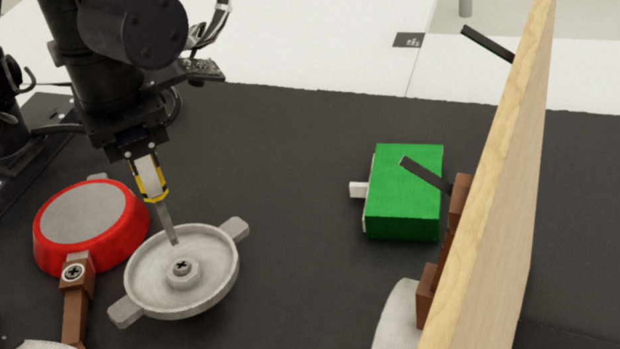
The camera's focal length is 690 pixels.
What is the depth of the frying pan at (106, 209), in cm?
76.5
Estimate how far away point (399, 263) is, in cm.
73.4
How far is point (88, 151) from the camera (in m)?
0.96
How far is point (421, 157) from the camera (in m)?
0.81
